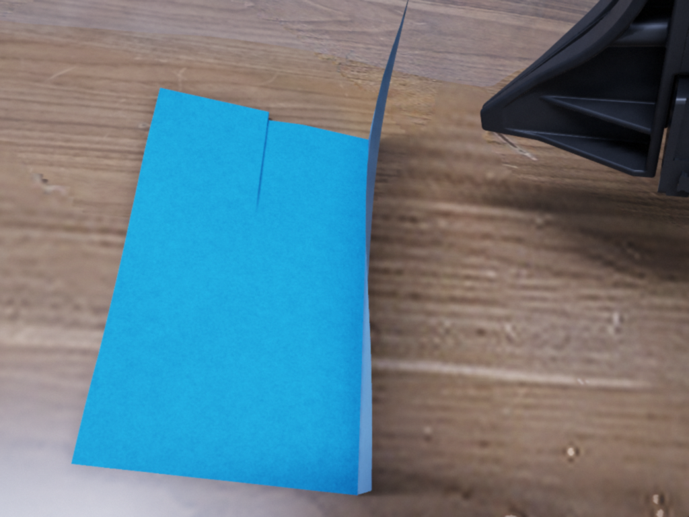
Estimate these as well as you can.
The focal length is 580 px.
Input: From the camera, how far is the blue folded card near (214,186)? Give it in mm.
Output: 341 millimetres.
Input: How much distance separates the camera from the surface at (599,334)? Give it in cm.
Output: 35.2 centimetres.
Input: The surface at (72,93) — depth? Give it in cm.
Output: 35.6 centimetres.
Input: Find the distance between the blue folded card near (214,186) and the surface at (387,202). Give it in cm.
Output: 10.6 centimetres.
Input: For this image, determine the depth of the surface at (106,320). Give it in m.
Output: 0.301 metres.
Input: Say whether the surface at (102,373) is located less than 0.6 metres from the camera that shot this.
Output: Yes.
